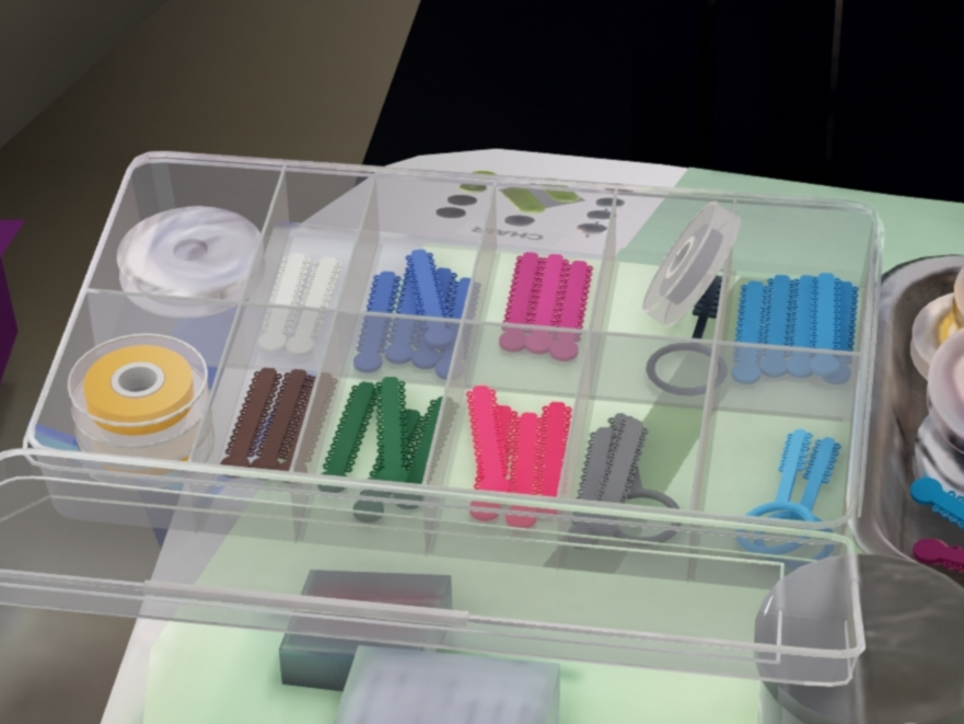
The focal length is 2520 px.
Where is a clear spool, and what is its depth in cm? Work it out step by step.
Position in the image: (668, 302)
Edges: (655, 319), (727, 209)
Size in pixels = sqrt((727 - 655)^2 + (319 - 209)^2) = 131 px
Actual size: about 4.9 cm
Distance from the camera = focal length * actual size / size in pixels = 2520 * 4.9 / 131 = 94.3 cm
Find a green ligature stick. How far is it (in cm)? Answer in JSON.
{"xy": [387, 387], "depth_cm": 93.0}
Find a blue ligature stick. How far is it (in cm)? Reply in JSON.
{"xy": [755, 297], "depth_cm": 96.8}
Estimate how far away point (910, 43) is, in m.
2.112
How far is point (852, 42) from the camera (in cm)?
211.8
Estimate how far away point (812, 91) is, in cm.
182.3
